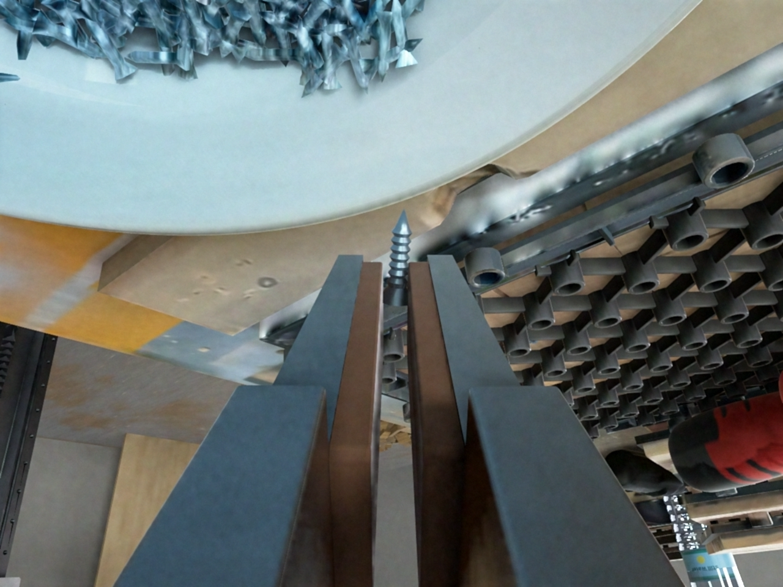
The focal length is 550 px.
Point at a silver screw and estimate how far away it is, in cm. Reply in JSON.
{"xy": [399, 293], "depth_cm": 8.0}
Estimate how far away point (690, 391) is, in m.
0.34
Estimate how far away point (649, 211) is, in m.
0.18
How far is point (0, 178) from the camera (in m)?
0.12
